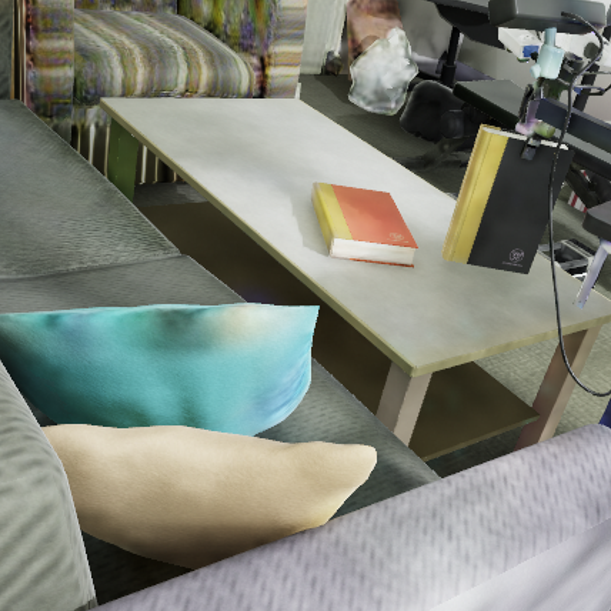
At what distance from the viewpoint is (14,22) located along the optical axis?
7.167ft

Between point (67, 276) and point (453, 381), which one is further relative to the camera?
point (453, 381)

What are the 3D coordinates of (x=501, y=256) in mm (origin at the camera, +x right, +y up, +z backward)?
(357, 90, -1507)

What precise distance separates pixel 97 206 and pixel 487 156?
739 mm

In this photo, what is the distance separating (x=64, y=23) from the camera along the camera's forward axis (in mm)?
2143

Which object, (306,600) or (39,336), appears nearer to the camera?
(306,600)

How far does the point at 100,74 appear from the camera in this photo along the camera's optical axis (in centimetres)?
226.0

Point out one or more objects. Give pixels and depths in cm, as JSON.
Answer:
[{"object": "red book", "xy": [347, 211], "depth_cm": 157.5}]

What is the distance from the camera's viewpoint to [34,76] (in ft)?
7.104

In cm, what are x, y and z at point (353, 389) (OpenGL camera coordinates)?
(9.3, -16.2, -161.1)

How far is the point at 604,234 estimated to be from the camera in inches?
42.59

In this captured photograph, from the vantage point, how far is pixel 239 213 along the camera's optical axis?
5.165 ft

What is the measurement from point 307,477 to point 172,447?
9.6cm

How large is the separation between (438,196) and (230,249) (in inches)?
20.14

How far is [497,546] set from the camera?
66.0 cm

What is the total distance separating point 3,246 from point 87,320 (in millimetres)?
742

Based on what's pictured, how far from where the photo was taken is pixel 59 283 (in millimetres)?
1367

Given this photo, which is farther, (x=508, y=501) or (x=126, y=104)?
(x=126, y=104)
